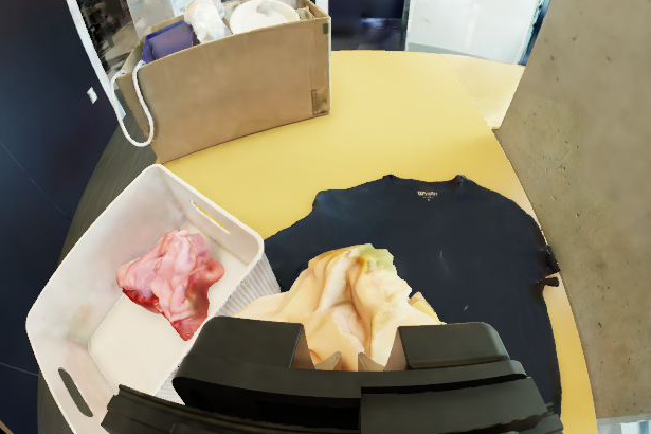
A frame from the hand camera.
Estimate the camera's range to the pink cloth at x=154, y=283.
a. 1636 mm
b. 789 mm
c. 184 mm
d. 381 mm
d
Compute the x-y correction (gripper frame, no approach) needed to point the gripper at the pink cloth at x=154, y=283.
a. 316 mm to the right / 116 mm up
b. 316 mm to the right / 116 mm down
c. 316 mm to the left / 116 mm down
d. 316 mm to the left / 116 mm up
c
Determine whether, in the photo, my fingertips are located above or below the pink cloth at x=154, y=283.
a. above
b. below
b
